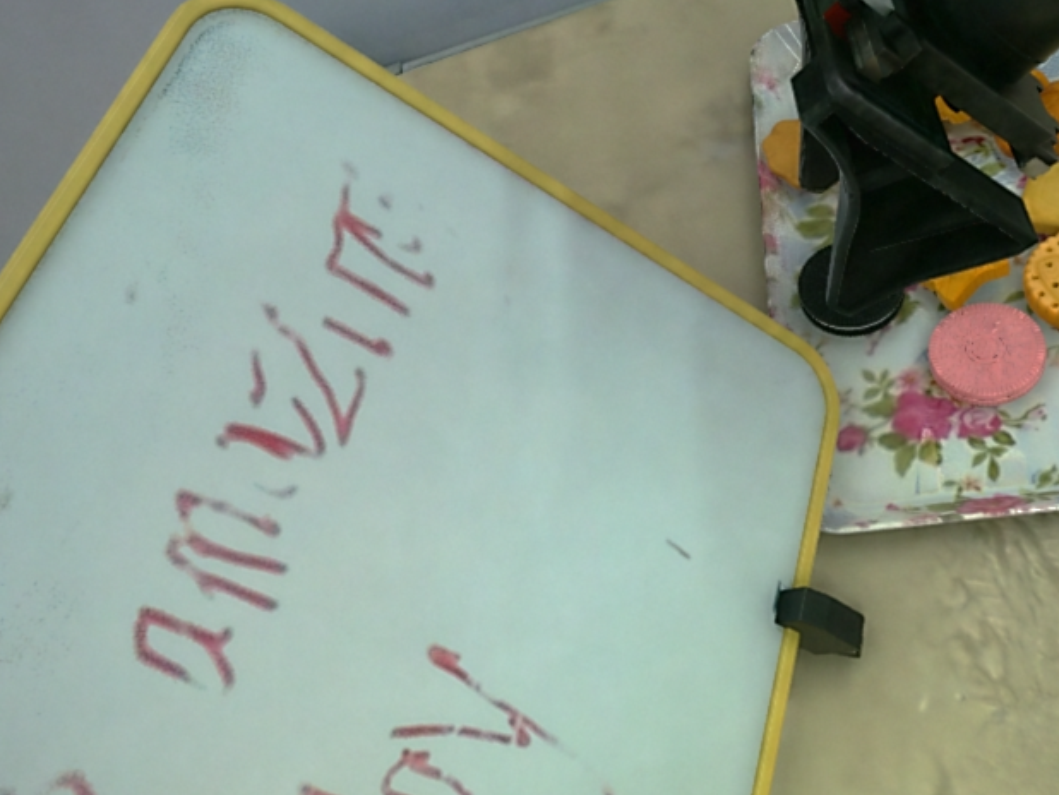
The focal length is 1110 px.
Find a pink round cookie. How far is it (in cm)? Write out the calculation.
Pixel: (1008, 353)
Edge pixels: (929, 354), (1046, 354)
Span in the image = 1046 - 929 = 117 px
Real span: about 4.5 cm
Depth = focal length * real span / span in the image = 1110 * 4.5 / 117 = 42.7 cm
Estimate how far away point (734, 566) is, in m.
0.395
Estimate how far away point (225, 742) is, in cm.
28.9
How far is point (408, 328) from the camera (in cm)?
35.3
